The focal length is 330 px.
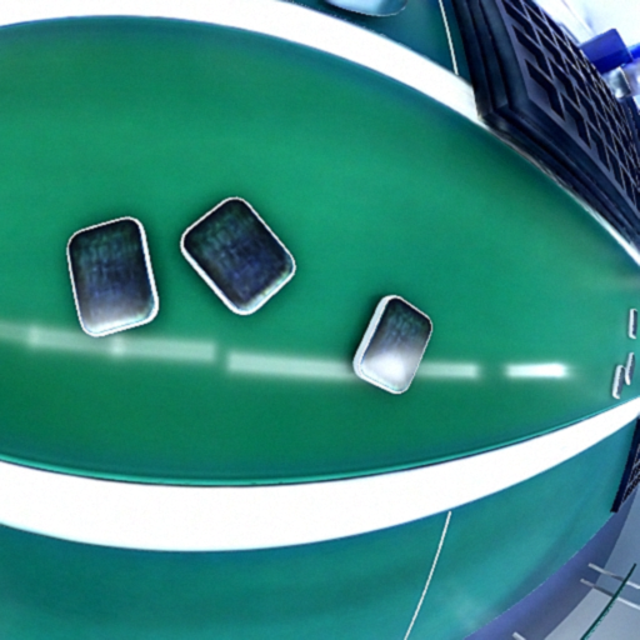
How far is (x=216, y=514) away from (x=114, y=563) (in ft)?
0.24

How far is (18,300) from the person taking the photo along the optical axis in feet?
0.35

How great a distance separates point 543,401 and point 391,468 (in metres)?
0.18

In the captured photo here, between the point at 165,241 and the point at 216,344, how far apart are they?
0.175 feet

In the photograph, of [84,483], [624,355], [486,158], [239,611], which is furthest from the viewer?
[624,355]

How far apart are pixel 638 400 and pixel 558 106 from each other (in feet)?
2.00

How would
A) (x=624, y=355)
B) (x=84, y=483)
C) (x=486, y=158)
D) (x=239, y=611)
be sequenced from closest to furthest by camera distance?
(x=84, y=483) < (x=239, y=611) < (x=486, y=158) < (x=624, y=355)

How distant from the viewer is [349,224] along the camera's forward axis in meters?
0.17

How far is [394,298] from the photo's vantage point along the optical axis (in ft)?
0.55

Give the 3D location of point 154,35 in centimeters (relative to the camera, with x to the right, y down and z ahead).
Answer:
(-9.7, -16.7, 12.2)

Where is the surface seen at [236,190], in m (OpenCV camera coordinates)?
(-0.040, -0.063, 0.147)

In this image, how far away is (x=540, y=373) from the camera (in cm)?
24.7

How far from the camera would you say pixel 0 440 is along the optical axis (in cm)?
10.1

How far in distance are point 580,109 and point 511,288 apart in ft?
0.76

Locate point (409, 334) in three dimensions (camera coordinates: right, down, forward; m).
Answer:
(0.048, 0.008, 0.173)

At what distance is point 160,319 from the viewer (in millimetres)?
136

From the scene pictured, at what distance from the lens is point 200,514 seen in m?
0.14

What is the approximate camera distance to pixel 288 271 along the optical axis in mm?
147

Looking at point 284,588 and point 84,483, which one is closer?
point 84,483

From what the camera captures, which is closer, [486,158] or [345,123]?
[345,123]

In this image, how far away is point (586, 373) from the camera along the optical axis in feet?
0.96

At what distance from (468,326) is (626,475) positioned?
693mm

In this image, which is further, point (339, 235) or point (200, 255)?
point (339, 235)
